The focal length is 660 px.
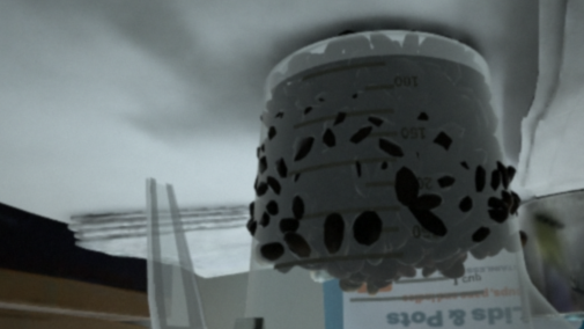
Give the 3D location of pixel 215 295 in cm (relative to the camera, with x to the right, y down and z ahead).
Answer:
(-13.0, 22.3, 112.3)

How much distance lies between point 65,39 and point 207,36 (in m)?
0.040

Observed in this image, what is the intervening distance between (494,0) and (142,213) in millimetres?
280

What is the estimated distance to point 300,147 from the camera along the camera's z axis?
16.9 cm

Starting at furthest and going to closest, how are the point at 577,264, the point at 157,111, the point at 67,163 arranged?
1. the point at 577,264
2. the point at 67,163
3. the point at 157,111

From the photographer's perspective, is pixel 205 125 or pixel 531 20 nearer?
pixel 531 20

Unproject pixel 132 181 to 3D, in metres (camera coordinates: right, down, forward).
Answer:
(-0.081, 0.008, 0.334)

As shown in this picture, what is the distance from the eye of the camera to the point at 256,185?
0.623 feet

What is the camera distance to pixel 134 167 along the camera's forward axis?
310 millimetres

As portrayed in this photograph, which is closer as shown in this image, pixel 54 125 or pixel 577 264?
pixel 54 125

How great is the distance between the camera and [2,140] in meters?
0.269

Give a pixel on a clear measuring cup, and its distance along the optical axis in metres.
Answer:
(474,282), 0.154 metres

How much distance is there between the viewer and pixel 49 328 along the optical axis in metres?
0.875

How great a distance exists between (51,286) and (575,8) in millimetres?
781

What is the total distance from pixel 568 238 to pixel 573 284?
2.5cm

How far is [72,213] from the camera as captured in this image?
0.405 metres

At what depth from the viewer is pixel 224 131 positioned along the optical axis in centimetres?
26.3

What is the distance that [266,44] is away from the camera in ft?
0.625
